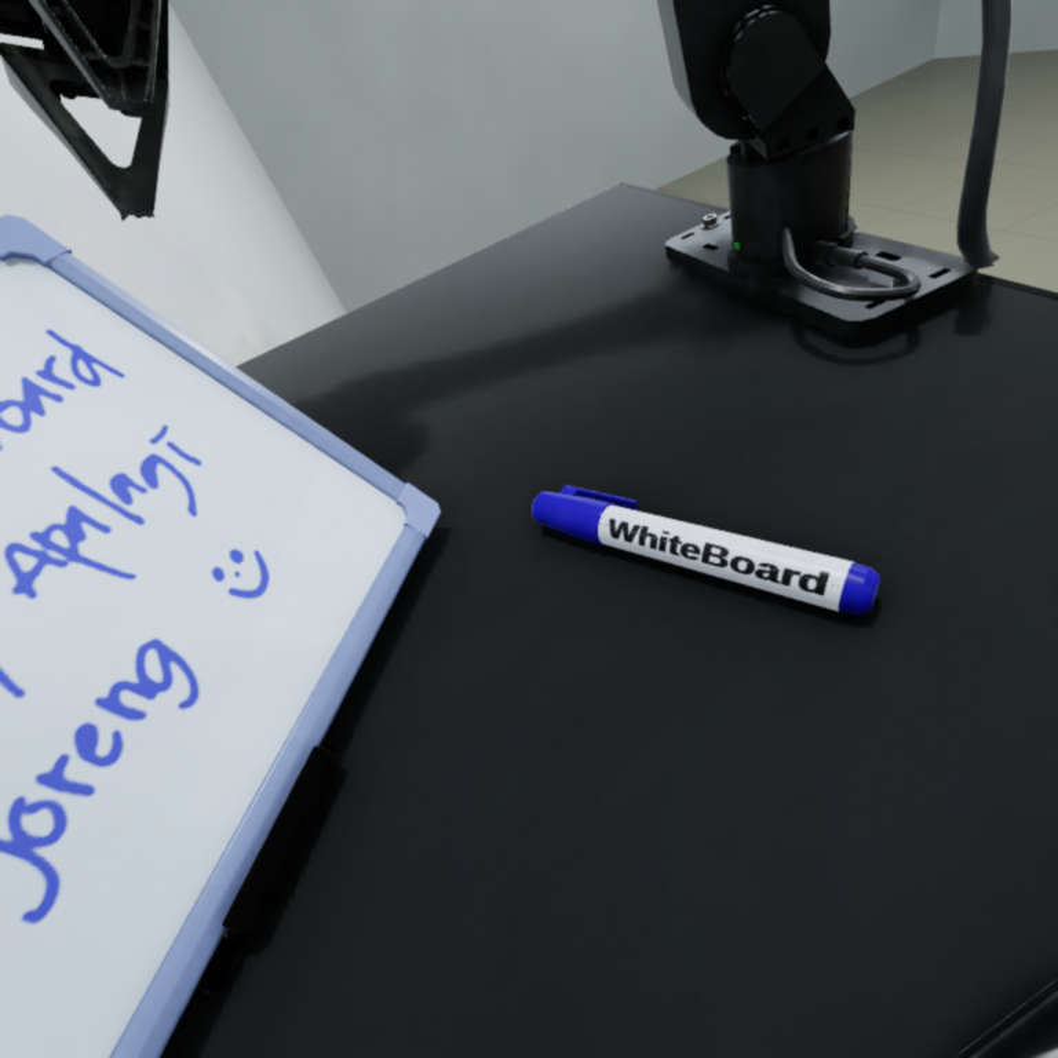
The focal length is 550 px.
- To grasp the white marker near (785, 569), what opening width is needed? I need it in centimetres.
- 1.6 cm
- How far do you reckon the black stand near (255, 887) is from the white marker near (785, 569)? I need it in centimetres.
- 19.1 cm
- Determine the length of the white marker near (785, 569). I need it in centimetres.
- 9.7 cm
- the depth at the black stand? I need it in centimetres.
- 16.5 cm
